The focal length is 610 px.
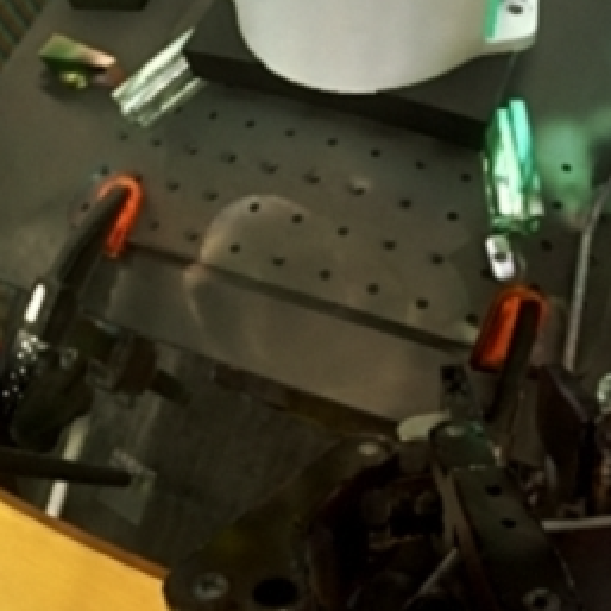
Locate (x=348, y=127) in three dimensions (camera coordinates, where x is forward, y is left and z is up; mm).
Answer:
(335, -23, 101)

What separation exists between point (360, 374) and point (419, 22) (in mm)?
172

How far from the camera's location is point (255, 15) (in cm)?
27.8

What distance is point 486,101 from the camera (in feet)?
0.890

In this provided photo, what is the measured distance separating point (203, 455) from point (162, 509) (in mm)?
139

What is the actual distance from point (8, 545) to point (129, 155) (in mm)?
234

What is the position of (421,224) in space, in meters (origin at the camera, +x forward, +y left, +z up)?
(0.309, -0.060, 0.042)

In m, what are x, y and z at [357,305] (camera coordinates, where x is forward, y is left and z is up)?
(0.300, -0.026, 0.000)

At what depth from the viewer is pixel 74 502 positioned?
45.82 inches

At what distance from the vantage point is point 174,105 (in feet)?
1.166

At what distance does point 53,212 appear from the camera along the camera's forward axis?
1.201 feet

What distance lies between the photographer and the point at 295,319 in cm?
31.6

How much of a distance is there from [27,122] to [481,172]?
31.4 cm

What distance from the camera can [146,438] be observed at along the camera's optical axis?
1.183 m

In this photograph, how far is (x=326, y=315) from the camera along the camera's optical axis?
31.4 cm

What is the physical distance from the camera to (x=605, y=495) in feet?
0.348
